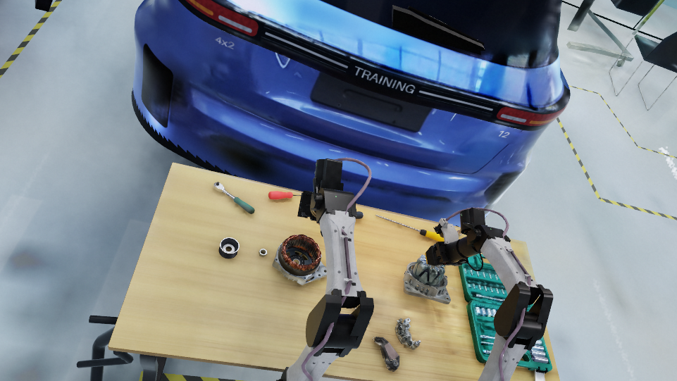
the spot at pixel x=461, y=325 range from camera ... 1.47 m
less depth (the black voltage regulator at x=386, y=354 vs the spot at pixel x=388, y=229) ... The black voltage regulator at x=386, y=354
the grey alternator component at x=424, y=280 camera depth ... 1.44 m
